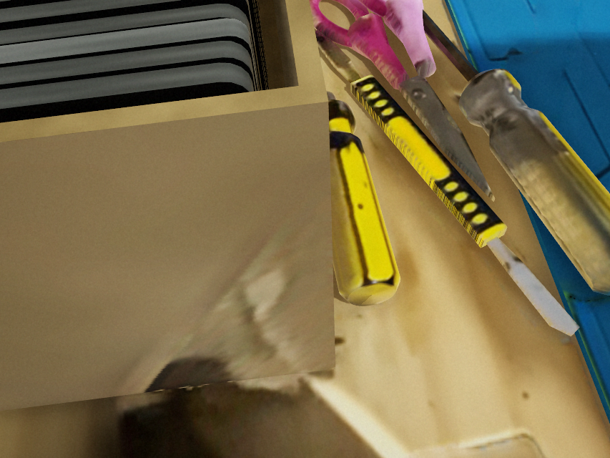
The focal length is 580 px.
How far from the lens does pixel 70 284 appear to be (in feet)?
0.349

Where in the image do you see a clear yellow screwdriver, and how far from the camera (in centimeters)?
(523, 154), 17.4 centimeters

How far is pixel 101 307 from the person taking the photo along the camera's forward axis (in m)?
0.115

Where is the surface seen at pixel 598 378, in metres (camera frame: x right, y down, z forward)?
(0.078, 0.040, 0.154)

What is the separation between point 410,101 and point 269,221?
12.8 cm

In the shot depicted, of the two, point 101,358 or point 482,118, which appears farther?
point 482,118

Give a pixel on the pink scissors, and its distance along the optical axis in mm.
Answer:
(370, 35), 221 mm

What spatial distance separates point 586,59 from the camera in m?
0.218

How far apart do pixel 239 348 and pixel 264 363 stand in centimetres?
1.3

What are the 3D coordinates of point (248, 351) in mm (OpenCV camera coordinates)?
(-14, 31, 144)

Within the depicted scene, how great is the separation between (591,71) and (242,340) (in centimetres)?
16.7

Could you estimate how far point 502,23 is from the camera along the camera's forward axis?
0.760 feet

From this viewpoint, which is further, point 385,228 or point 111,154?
point 385,228

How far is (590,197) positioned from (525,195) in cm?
1.9

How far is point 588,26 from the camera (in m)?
0.228

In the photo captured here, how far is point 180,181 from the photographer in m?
0.085

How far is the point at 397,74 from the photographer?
0.212 m

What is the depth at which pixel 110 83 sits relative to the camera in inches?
3.14

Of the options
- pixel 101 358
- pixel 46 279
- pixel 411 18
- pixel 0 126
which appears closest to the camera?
pixel 0 126
